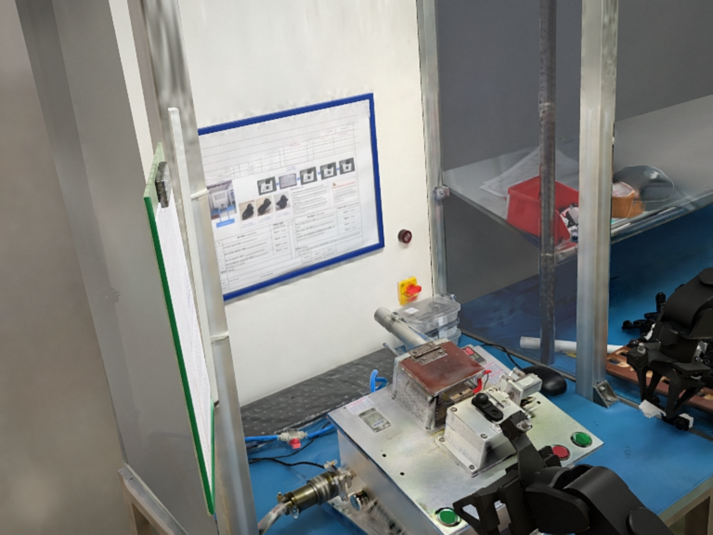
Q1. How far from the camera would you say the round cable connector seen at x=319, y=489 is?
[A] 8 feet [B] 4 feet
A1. [B] 4 feet

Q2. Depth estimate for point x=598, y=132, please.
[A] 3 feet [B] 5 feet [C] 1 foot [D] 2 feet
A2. [B] 5 feet

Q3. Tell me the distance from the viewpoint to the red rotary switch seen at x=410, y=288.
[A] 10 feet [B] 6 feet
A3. [B] 6 feet

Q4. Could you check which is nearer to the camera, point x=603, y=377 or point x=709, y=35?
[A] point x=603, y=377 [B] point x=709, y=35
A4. [A] point x=603, y=377

